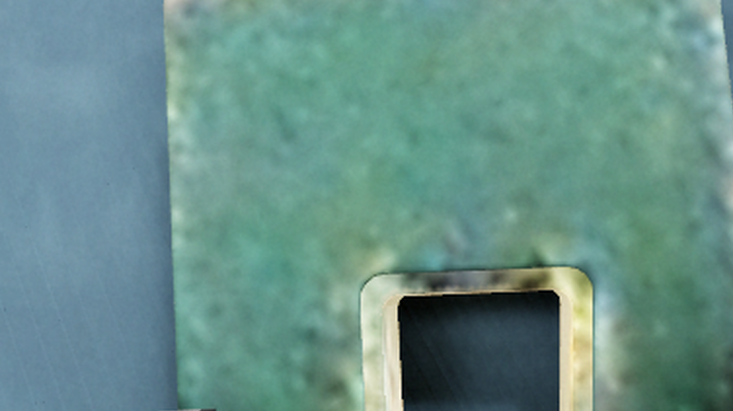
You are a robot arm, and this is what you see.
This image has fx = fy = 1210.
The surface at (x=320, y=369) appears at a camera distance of 14.8 cm.
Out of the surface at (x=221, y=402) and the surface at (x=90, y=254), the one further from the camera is the surface at (x=90, y=254).
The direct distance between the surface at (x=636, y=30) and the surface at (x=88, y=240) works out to 8.6 cm.
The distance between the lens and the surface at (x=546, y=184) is 14.6 cm.
